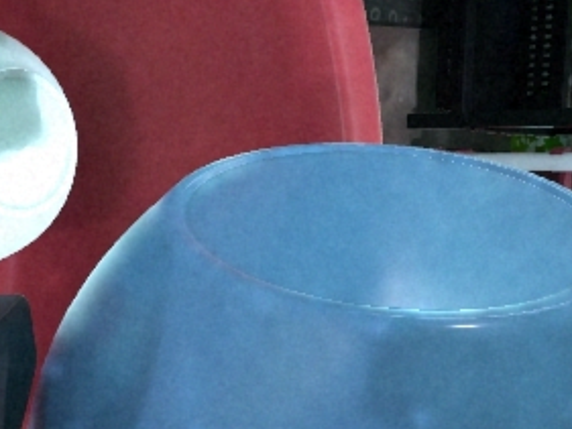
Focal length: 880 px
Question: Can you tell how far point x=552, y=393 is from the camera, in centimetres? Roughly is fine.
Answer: around 8 cm

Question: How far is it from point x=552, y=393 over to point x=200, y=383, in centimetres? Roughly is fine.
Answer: around 3 cm

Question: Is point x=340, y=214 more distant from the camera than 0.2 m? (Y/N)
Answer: N

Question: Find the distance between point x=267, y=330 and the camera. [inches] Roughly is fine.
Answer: around 3 in

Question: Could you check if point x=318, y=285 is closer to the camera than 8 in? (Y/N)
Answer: Y

